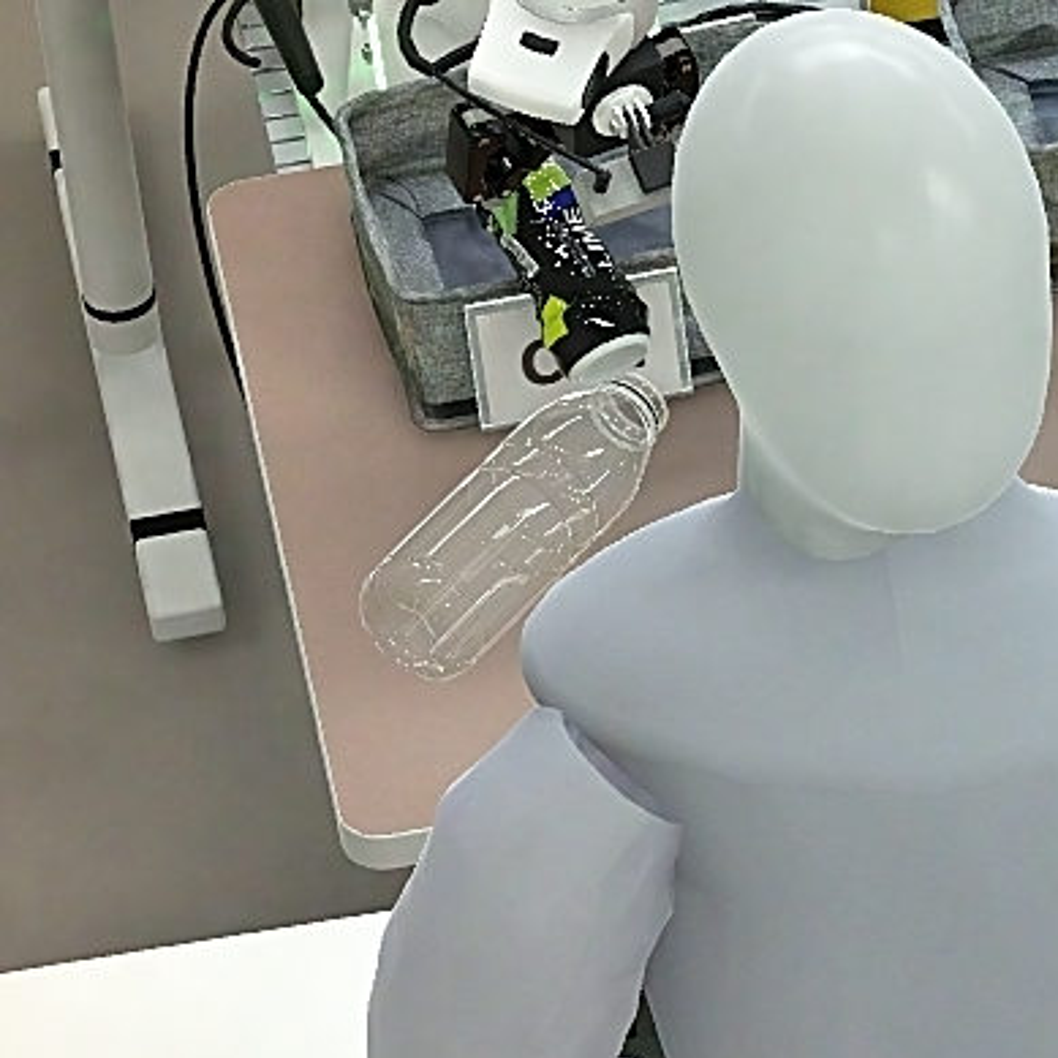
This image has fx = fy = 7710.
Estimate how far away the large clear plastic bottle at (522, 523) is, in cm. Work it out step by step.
Real span: about 7.5 cm
Opposite edges: (472, 473), (566, 568)
Span in pixels = sqrt((566 - 472)^2 + (568 - 473)^2) = 134 px
Depth = focal length * real span / span in pixels = 7710 * 7.5 / 134 = 431.5 cm
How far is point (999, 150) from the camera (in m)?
3.20
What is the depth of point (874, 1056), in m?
3.46
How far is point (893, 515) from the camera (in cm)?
326.5
